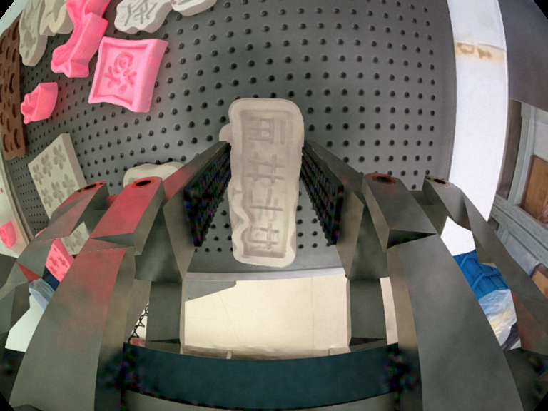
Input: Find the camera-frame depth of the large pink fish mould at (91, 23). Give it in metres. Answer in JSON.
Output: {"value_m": 0.101}
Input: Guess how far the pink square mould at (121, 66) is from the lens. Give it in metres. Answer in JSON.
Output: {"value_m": 0.130}
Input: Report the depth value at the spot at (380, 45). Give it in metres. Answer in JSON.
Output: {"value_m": 0.126}
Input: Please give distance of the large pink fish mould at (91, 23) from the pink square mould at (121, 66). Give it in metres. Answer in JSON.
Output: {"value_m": 0.058}
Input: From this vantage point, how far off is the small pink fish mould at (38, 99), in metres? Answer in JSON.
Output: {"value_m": 0.124}
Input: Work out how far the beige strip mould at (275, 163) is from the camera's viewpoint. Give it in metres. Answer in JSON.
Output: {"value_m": 0.126}
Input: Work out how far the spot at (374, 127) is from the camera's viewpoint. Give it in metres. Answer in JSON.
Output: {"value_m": 0.155}
